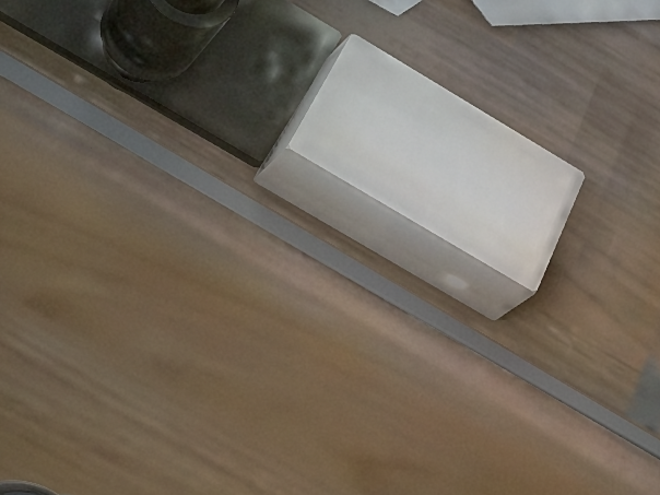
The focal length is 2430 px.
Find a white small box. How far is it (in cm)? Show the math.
Pixel: (447, 220)
Opposite edges: (299, 104), (551, 256)
Size in pixels = sqrt((551 - 299)^2 + (256 - 104)^2) = 294 px
Real size: about 14.4 cm
Distance = focal length * real size / size in pixels = 2430 * 14.4 / 294 = 119.0 cm
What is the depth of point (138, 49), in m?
1.12
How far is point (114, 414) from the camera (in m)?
1.07
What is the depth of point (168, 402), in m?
1.09
